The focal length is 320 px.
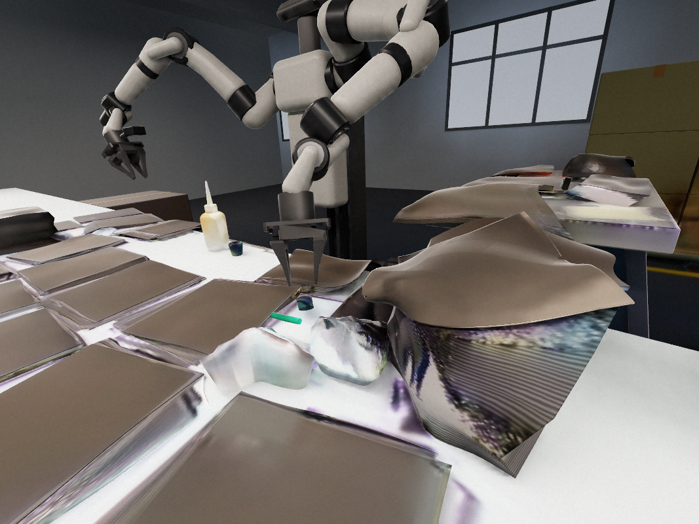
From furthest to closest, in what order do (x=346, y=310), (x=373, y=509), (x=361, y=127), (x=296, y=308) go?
1. (x=361, y=127)
2. (x=296, y=308)
3. (x=346, y=310)
4. (x=373, y=509)

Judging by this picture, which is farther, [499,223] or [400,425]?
[499,223]

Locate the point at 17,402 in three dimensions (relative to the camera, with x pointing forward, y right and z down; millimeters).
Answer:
(337, -363, 153)

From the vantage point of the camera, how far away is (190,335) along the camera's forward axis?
0.457m

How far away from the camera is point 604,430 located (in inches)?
11.91

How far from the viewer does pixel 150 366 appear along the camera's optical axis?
1.278 feet

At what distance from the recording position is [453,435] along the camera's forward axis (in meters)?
0.283

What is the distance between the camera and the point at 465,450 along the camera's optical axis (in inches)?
11.17

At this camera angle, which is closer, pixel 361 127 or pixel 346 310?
pixel 346 310

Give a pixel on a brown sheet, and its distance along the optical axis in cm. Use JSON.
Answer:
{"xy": [509, 253], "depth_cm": 34.6}

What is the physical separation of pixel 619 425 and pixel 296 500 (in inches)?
11.58

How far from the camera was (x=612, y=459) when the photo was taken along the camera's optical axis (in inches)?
10.86

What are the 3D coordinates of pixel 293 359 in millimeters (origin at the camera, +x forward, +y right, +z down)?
(337, -59, 103)

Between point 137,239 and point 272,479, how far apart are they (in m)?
0.979

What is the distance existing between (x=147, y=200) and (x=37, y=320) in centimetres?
161.5

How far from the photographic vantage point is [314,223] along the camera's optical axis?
49.2cm

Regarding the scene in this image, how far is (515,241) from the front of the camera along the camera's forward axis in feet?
1.242

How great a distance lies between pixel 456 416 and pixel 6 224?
1242 millimetres
